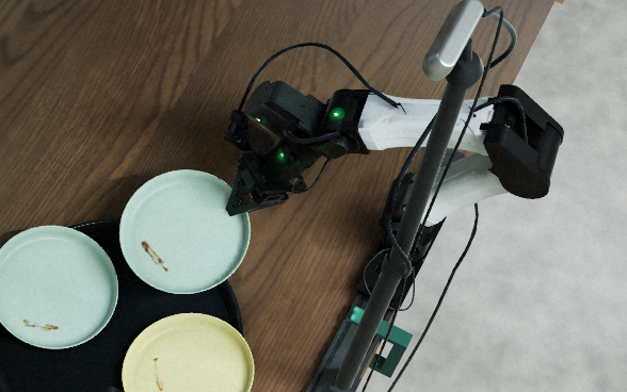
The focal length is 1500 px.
Q1. Tell me the distance between the yellow plate located at x=207, y=381 and the spot at x=369, y=370.
A1. About 0.92 metres, straight-line.

Q2. Tell me the distance from the viewpoint to the yellow plate located at x=207, y=381.
A2. I'd say 2.10 metres.

Q3. The spot at x=250, y=115 — depth?
A3. Roughly 2.00 metres from the viewpoint.

Q4. Is the spot at x=398, y=274 at a shallower depth than the spot at x=369, y=370? Yes or no?
A4. Yes.

Q5. Camera distance of the spot at x=225, y=331?
A5. I'd estimate 2.14 metres.

Q6. Can you tell how far the spot at x=370, y=363 is from the camera?
A6. That's 2.27 metres.

Q7. distance from the spot at x=540, y=382 to the spot at x=398, y=274?
A7. Straight line: 1.35 metres.

Q8. Give me the range from the camera to the spot at x=540, y=382.
A8. Somewhere near 3.02 metres.

